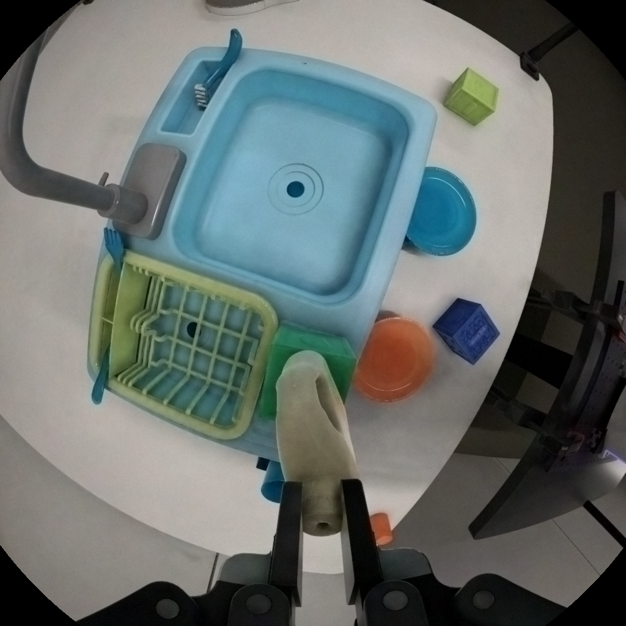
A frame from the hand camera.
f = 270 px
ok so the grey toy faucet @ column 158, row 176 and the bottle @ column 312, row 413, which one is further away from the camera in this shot grey toy faucet
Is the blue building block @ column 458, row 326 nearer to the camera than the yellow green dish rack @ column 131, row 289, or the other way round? yellow green dish rack
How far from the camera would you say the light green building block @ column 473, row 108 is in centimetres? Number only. 23.7
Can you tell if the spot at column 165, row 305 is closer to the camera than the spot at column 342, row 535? No.
